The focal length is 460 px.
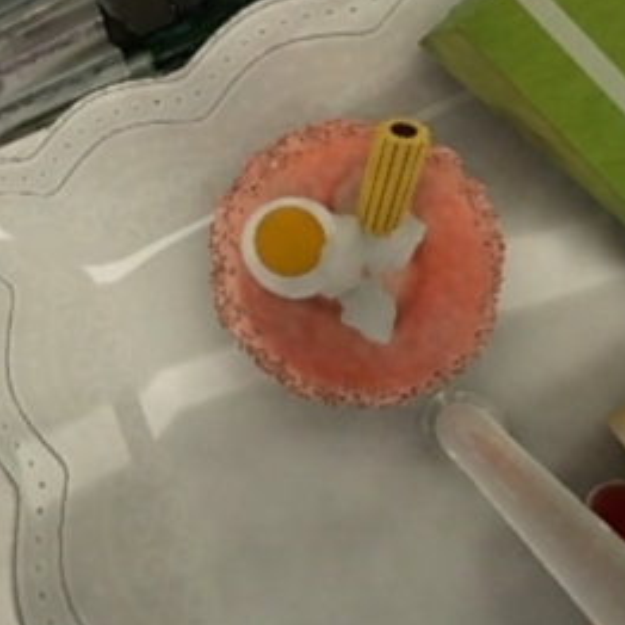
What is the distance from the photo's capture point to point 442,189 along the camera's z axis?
78mm

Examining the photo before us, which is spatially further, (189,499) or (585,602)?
(189,499)

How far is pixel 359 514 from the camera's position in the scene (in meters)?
0.115

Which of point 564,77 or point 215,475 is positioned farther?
point 215,475

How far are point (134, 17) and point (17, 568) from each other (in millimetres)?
247

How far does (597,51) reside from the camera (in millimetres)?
79

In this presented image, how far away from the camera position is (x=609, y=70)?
0.081 metres

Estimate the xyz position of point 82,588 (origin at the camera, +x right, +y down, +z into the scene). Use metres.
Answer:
(-0.051, 0.055, 0.105)

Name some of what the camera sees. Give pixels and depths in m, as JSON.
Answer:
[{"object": "pink cupcake", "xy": [366, 237], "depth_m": 0.076}]

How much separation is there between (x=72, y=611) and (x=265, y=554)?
0.041m

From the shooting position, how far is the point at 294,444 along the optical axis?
0.372 ft

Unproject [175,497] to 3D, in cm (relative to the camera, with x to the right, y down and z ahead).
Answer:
(-3.4, 3.9, 11.3)

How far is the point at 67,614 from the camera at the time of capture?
0.103 metres

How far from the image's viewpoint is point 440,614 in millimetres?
116

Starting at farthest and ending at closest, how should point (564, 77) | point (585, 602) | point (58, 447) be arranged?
point (58, 447) → point (564, 77) → point (585, 602)

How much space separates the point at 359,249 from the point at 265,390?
50 millimetres

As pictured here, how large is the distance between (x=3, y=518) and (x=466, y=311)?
28.1 centimetres

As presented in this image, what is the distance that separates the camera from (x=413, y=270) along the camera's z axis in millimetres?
78
